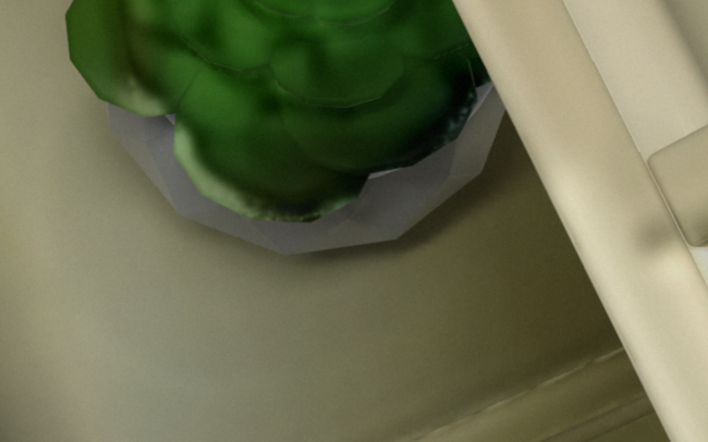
[request] What's the distance from my viewpoint to point [374, 438]? (in millimetres)
[reply] I'd say 357 mm.
[request] How far away does point [489, 11] sit from the point where this was shot? (in millimetres)
[reply] That's 168 mm.
[request] Out of point [574, 222] and point [392, 331], which is closer in?
[reply] The nearer one is point [574, 222].
[request] For this photo, is point [197, 125] or point [50, 352] closer to the camera?
[reply] The closer one is point [197, 125].
